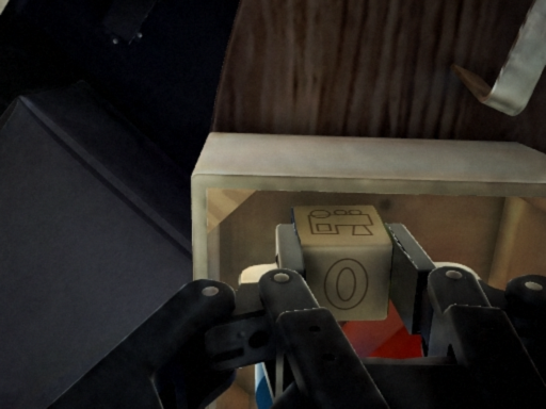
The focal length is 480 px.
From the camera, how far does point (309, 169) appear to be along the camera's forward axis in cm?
14.9

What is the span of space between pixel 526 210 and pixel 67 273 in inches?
35.79

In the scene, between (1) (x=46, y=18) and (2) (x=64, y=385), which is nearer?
(2) (x=64, y=385)

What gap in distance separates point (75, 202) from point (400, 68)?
82.6cm

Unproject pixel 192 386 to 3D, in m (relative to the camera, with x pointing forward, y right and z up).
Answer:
(0.120, -0.020, -0.045)

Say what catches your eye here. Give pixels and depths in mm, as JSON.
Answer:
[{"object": "long metal bar", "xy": [508, 101], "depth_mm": 156}]

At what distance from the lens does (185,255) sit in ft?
3.15

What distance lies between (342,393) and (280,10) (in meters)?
0.15

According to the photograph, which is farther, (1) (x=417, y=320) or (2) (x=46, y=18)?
(2) (x=46, y=18)

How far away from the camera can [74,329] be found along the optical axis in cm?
97.4

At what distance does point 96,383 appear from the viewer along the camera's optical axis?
88mm

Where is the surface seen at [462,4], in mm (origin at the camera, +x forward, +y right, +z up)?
(187, 73, 77)

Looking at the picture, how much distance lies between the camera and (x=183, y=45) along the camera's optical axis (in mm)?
1155

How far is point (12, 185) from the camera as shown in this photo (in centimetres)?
89.1

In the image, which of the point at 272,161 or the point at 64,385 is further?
the point at 64,385

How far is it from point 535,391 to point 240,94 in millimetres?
149

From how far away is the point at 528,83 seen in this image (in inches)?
6.09

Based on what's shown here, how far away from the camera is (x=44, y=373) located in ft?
3.29
